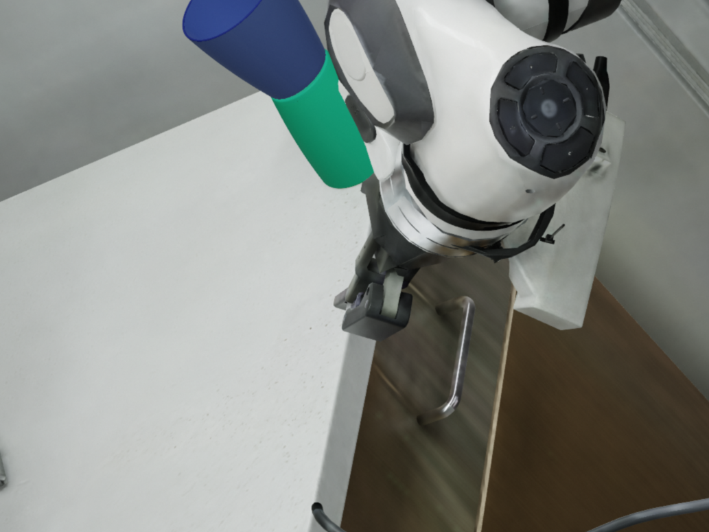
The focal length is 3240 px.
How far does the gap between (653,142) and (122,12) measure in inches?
16.57

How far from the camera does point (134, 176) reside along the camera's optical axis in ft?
8.052

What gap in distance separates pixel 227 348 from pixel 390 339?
113mm

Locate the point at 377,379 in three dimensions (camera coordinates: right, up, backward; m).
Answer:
(0.015, -0.077, -2.212)

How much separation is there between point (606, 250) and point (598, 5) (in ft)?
2.576

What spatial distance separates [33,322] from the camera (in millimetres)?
2411

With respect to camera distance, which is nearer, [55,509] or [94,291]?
[55,509]

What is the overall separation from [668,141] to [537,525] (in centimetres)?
35.4

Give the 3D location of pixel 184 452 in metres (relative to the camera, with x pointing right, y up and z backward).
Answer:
(-0.115, -0.125, -2.185)

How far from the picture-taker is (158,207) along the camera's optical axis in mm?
2405

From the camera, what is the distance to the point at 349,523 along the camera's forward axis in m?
2.129

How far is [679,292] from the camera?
2628 millimetres

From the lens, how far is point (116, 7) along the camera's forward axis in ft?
8.128

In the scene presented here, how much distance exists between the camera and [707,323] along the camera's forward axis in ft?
8.701

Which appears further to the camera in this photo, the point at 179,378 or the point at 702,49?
the point at 702,49

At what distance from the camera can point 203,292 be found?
7.530 ft
